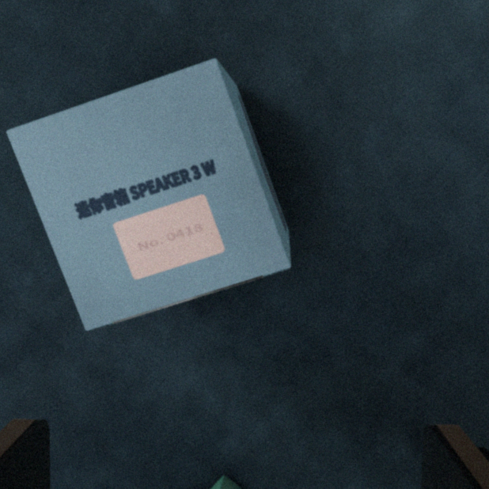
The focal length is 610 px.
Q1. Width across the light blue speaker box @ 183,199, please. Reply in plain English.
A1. It measures about 0.075 m.

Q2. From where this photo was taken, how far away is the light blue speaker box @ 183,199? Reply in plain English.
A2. About 0.193 m.

